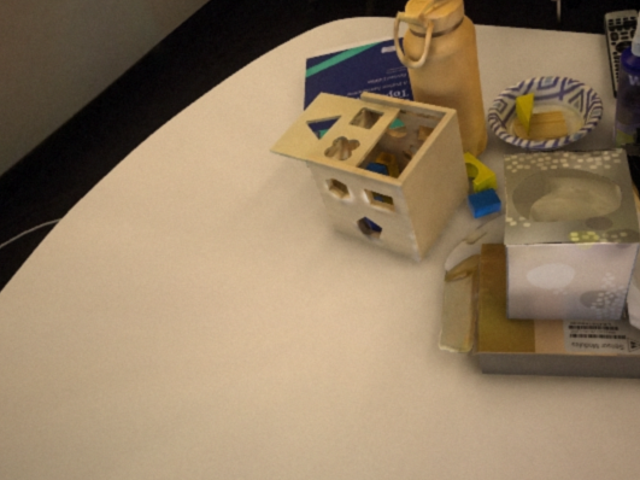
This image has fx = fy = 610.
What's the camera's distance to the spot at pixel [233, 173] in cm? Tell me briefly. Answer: It's 100.8 centimetres away.
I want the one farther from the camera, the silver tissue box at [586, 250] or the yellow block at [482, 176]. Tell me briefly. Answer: The yellow block lies farther out.
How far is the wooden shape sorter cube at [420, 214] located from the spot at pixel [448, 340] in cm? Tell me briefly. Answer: approx 16.4 centimetres
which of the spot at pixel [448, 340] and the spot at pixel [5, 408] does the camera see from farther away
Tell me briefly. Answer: The more distant is the spot at pixel [5, 408].
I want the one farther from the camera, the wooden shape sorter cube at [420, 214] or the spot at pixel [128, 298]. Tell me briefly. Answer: The farther one is the spot at pixel [128, 298].
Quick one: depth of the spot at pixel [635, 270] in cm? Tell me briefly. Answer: Roughly 59.8 centimetres from the viewpoint.
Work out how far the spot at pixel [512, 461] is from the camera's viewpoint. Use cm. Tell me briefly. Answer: Maybe 59.6 centimetres.
